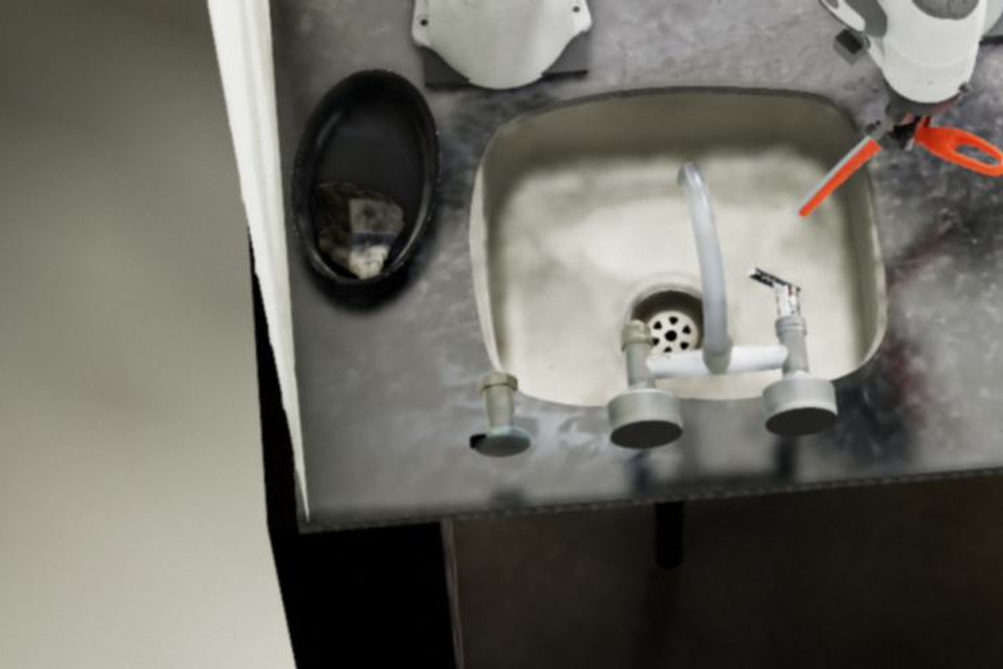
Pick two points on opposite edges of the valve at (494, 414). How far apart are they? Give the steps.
Actual size ≈ 8.1 cm
Opposite edges: (485, 376), (504, 457)
Apparent size = √((504 − 485)² + (457 − 376)²) = 83 px
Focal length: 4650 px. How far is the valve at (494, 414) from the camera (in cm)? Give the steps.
Depth = focal length × actual size / apparent size = 4650 × 8.1 / 83 = 453.8 cm
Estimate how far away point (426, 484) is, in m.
4.677
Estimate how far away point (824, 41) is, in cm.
486.4
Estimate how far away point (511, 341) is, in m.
4.953
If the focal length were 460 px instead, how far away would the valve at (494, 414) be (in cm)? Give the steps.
Depth = focal length × actual size / apparent size = 460 × 8.1 / 83 = 44.9 cm
